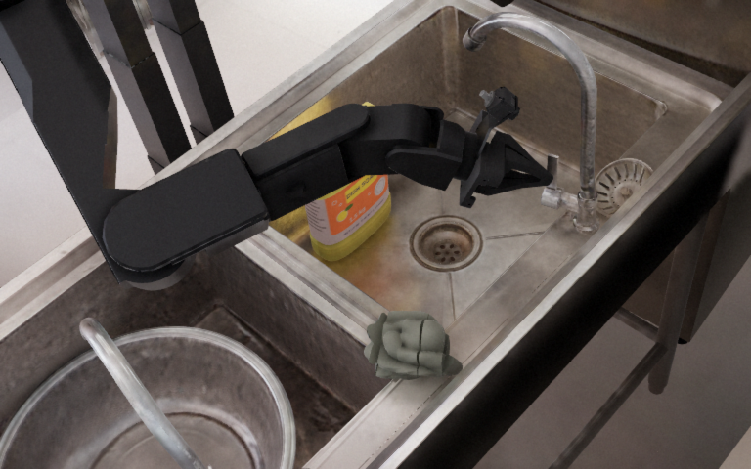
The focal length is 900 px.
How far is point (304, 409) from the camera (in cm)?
123.5
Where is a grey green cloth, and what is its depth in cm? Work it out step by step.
Pixel: (399, 354)
Opposite edges: (366, 345), (449, 345)
Size in pixels = 449 - 366 = 83 px
Physical size ≈ 9.2 cm
Distance = focal length * physical size / size in pixels = 900 * 9.2 / 83 = 99.8 cm
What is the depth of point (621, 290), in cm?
102.0
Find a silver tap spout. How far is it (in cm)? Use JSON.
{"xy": [586, 146], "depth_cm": 100.5}
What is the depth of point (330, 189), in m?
1.02
